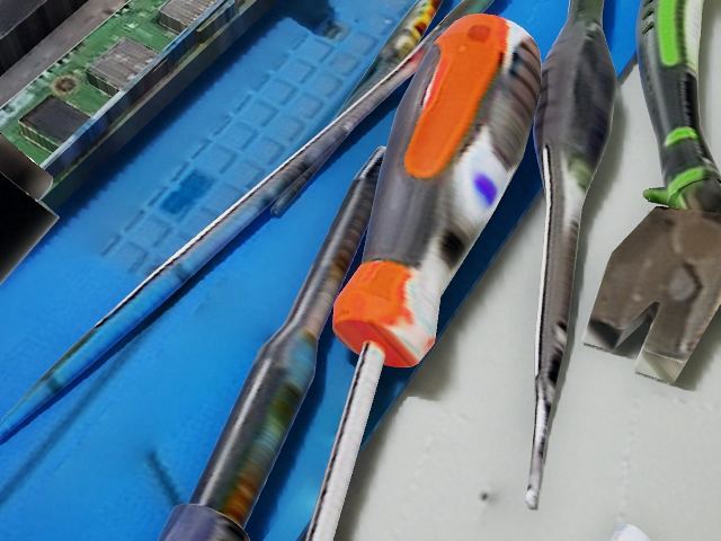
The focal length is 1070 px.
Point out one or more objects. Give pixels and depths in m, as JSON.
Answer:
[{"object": "thin metal tweezers", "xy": [388, 74], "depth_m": 0.248}]

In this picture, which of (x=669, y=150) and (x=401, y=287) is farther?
(x=669, y=150)

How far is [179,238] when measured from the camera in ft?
0.758

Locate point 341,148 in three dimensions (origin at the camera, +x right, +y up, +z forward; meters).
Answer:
(-0.004, 0.028, 0.244)

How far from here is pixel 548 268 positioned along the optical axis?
0.724 ft

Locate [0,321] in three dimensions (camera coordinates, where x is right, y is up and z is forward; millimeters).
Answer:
(-74, -11, 220)

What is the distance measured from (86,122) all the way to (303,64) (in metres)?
0.057

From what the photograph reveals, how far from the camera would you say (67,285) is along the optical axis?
0.736ft

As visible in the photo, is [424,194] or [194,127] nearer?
[424,194]

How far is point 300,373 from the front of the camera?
20.2 cm

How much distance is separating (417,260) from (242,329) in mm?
40

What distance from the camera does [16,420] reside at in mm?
205

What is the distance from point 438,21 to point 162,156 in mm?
77

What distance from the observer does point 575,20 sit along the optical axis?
0.808ft

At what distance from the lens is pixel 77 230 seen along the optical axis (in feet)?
0.760

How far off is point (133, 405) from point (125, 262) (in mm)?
34

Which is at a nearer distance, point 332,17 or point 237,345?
point 237,345

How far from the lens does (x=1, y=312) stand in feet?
0.724
